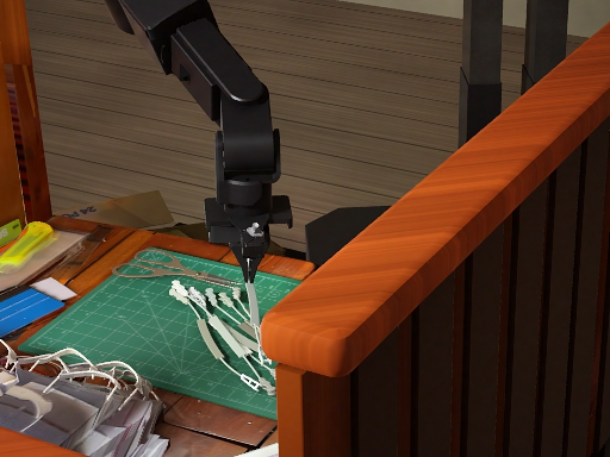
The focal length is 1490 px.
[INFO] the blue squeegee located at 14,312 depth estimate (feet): 6.2
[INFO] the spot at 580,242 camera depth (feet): 4.8
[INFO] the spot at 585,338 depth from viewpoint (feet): 5.1
